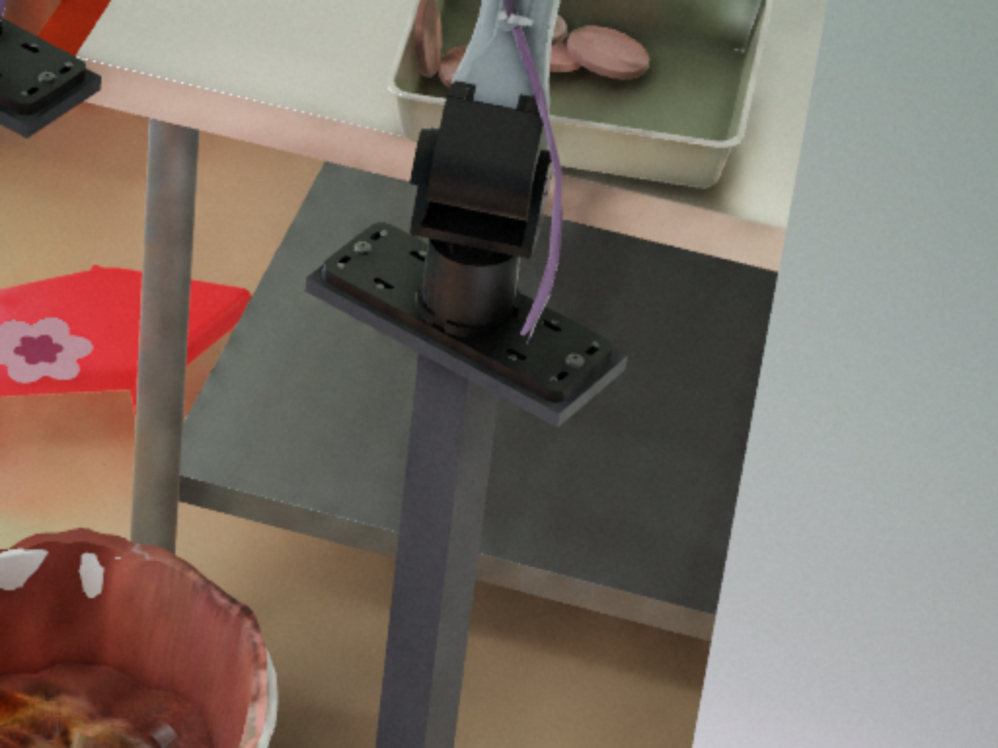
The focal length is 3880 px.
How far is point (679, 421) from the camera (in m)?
3.315
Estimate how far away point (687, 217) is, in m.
2.744
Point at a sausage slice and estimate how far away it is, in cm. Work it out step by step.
Location: (626, 53)
Opposite edges: (569, 37), (646, 68)
Span in the image = sqrt((646 - 569)**2 + (68 - 37)**2) = 83 px
Physical span ~ 6.1 cm
Depth = focal length * physical span / span in the image = 3880 * 6.1 / 83 = 285.2 cm
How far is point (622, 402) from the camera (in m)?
3.327
